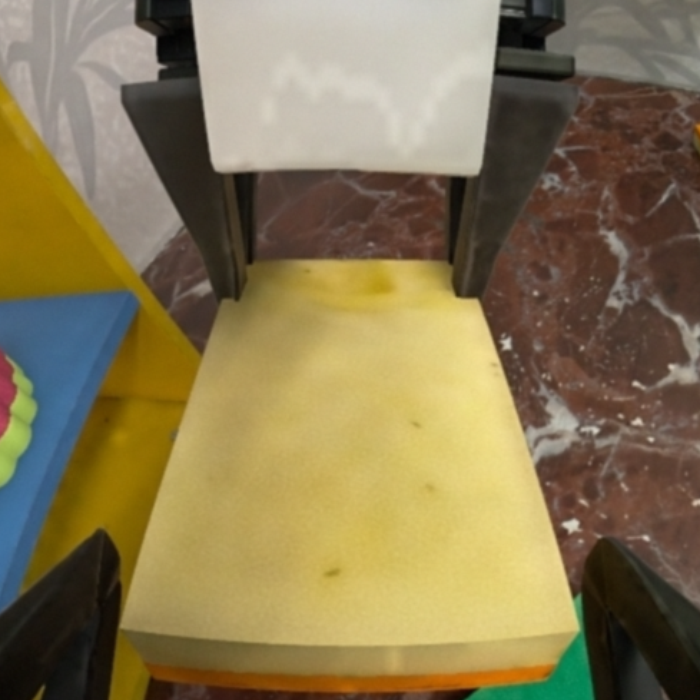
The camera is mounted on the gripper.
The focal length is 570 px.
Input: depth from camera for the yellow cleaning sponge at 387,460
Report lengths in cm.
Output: About 10.3 cm.
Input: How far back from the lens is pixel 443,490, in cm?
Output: 9.7 cm or so.
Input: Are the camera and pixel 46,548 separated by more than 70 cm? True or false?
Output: False
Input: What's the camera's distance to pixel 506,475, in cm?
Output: Roughly 9.9 cm.
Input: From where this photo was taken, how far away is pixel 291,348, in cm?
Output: The depth is 13.1 cm.
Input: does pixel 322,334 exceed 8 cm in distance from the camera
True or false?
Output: True
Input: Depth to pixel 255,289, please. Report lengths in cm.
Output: About 15.3 cm from the camera.
